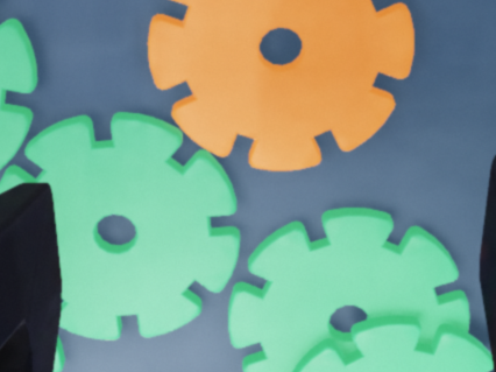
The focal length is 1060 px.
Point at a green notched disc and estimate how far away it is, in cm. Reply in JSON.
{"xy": [318, 267], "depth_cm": 14.2}
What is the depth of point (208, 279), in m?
0.143
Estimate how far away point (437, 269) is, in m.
0.142
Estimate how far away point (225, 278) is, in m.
0.143
